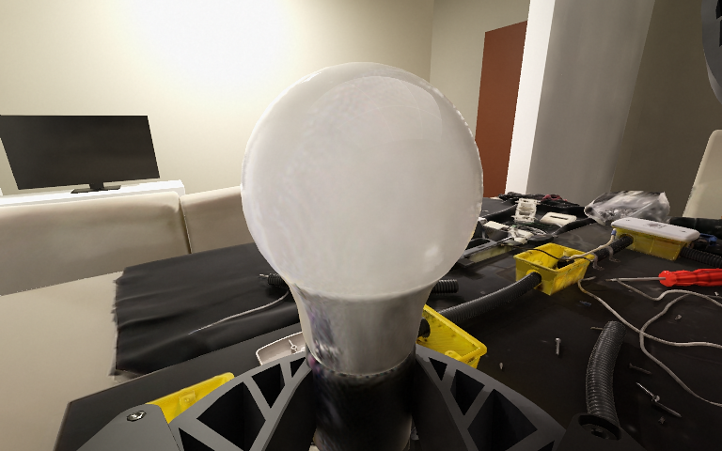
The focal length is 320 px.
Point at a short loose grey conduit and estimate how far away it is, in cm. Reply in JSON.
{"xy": [611, 343], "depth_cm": 33.6}
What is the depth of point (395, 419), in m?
0.09
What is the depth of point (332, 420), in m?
0.09
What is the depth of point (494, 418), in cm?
7.7
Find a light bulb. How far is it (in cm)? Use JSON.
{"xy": [400, 163], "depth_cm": 5.4}
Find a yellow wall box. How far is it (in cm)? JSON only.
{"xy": [539, 262], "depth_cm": 47.6}
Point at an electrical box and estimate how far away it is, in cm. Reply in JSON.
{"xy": [645, 235], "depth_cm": 60.4}
